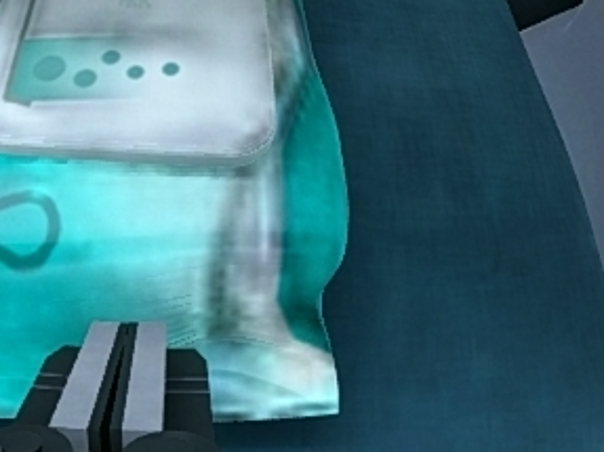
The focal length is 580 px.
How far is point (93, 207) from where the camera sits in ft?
0.343

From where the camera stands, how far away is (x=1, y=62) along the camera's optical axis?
10.8 centimetres

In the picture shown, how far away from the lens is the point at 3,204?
0.100 m

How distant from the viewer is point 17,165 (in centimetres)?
10.4

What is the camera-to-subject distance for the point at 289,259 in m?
0.113

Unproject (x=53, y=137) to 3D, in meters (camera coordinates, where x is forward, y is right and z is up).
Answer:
(0.103, -0.048, 0.016)

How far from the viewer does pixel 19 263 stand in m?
0.098

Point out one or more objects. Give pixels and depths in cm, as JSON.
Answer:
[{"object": "teal wet wipes pack", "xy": [165, 110], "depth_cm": 11.0}]

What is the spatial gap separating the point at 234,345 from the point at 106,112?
0.056 m

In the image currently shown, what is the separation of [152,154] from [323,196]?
0.116ft

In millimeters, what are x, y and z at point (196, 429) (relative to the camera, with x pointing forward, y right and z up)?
(77, -14, -29)

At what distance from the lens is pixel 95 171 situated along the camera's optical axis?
0.352 ft

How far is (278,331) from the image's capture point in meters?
0.120

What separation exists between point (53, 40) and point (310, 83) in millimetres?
60
